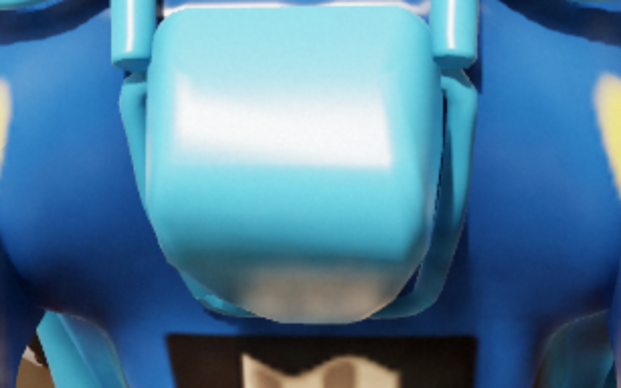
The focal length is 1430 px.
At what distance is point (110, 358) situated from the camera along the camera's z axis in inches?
6.93

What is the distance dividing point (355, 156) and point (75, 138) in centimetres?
2.9

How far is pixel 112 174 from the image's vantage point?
133 millimetres

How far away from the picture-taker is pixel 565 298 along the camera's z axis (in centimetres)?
14.1

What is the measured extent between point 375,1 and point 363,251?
0.87 inches

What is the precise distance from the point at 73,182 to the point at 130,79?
0.013 metres

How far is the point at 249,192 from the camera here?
117 mm

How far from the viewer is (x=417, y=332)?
149 millimetres

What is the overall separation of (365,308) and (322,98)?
2.7cm

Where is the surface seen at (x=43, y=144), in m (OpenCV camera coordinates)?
(-0.024, -0.005, 0.131)

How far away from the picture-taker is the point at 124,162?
13.2 centimetres

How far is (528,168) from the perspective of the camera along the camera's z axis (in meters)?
0.128

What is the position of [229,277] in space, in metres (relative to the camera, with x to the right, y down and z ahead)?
(-0.007, 0.007, 0.127)

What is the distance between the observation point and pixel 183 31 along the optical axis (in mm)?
121

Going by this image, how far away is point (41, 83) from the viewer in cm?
12.9

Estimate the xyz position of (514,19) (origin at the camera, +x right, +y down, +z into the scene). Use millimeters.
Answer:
(18, -15, 124)

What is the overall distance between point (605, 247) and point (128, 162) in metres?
0.045

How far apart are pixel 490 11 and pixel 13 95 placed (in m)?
0.043
